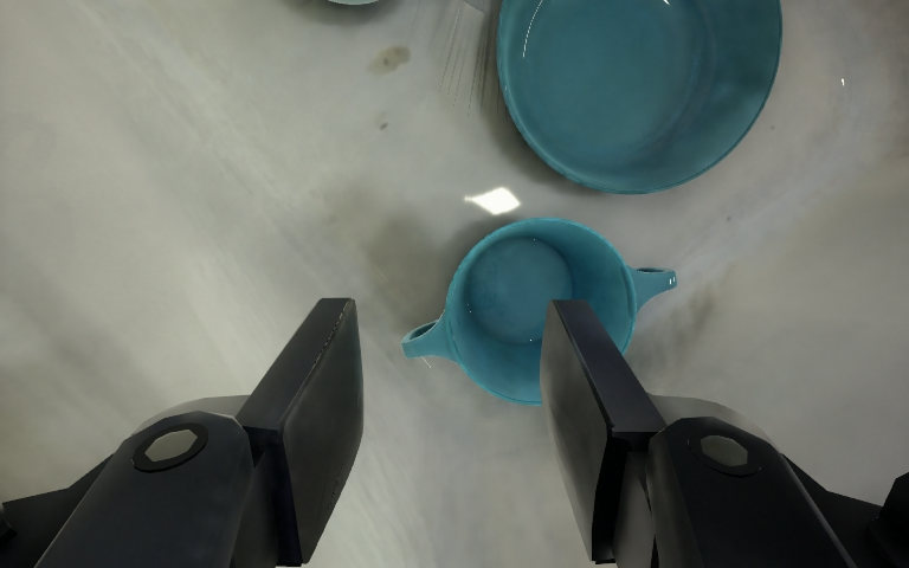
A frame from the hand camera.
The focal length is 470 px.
How far from the tips of my gripper is the spot at [469, 491]?
[A] 160 mm [B] 43 mm [C] 83 mm
[A] 160 mm
As viewed from the wrist camera, by how much is the spot at [392, 12] above or below the gripper's line?
[A] up 92 mm [B] down 92 mm
[A] up 92 mm
For the spot at [323, 169], what's the left/right correction for the gripper?
[A] left 78 mm [B] right 78 mm
[A] left 78 mm
State the lateral offset of the spot at [392, 12] with respect to the gripper tips.
[A] left 35 mm [B] right 35 mm
[A] left 35 mm
